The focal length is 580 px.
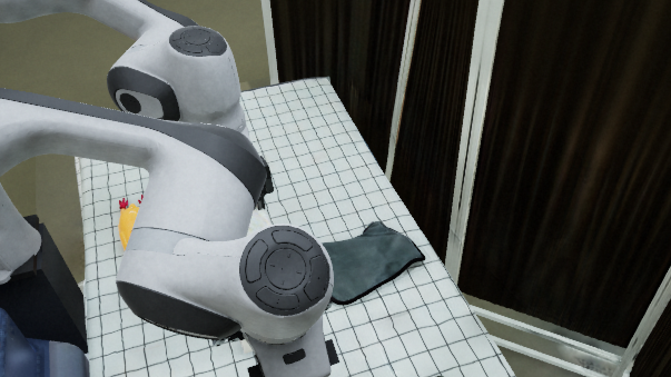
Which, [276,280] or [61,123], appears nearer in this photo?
[276,280]

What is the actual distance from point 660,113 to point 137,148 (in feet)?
3.330

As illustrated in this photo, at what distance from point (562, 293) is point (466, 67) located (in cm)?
68.4

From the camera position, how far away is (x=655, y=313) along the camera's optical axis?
56.34 inches

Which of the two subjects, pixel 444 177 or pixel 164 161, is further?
pixel 444 177

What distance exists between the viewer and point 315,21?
181.0 cm

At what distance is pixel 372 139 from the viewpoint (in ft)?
6.491

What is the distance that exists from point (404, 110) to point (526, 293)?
0.655 metres

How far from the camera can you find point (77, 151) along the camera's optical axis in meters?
0.490

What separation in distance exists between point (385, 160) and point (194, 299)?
158.8 cm

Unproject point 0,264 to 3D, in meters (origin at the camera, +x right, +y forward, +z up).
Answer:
(-0.677, 1.168, -0.153)

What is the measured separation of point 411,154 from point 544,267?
53.0cm

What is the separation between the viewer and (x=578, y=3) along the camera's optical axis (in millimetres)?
1049

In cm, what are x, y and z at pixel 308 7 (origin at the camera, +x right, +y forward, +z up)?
(-8.2, 179.0, 55.7)

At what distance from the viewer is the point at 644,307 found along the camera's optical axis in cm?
147.3

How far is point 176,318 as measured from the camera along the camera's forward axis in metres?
0.457

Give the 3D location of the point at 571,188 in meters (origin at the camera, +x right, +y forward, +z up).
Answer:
(0.537, 1.325, 0.000)

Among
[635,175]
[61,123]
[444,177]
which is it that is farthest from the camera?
[444,177]

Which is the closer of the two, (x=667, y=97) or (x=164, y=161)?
(x=164, y=161)

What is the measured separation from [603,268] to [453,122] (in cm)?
51.9

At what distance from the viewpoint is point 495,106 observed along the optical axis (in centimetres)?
126.3

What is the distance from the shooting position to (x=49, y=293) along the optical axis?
126.3cm

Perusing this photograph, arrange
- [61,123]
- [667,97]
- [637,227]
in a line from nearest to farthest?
1. [61,123]
2. [667,97]
3. [637,227]
